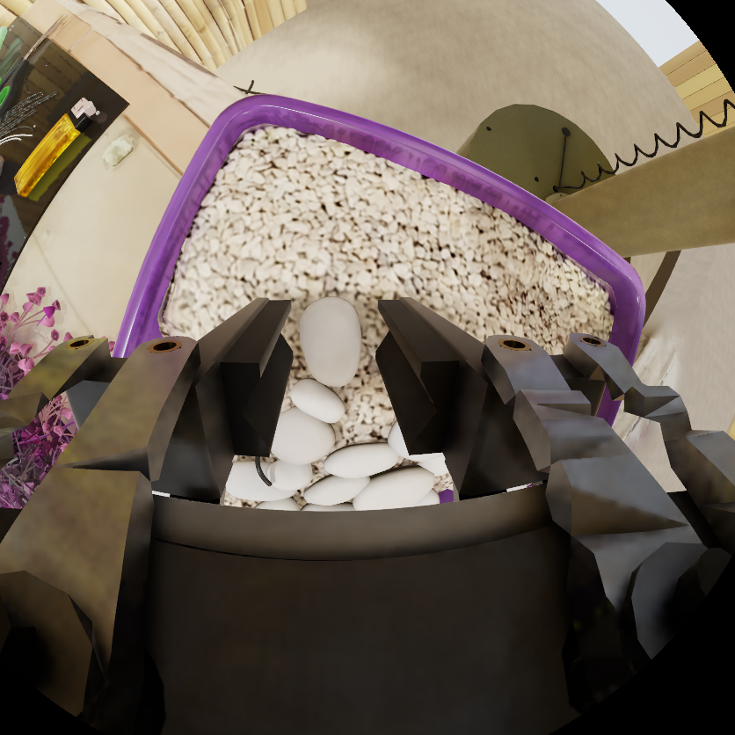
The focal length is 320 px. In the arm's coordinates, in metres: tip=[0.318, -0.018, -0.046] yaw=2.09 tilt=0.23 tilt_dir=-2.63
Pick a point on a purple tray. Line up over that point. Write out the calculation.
Purple tray: at (224, 127)
Going straight down, the gripper lands at: (334, 329)
Error right in the image ≈ -0.045 m
Error up in the image ≈ 0.083 m
Image right, in the arm's axes = (cos(yaw), sin(yaw)) = (cos(2.09), sin(2.09)) = (-0.496, 0.868)
Image up, in the arm's axes = (-sin(yaw), cos(yaw)) = (-0.868, -0.496)
Move = error right · image right + error up · image up = -0.045 · (-0.496, 0.868) + 0.083 · (-0.868, -0.496) = (-0.050, -0.080) m
New position = tip + move = (0.318, -0.018) + (-0.050, -0.080) = (0.268, -0.098) m
Length of the move = √((-0.050)² + (-0.080)²) = 0.094 m
Lined up before the move (within 0.02 m)? 0.094 ≥ 0.02, so no
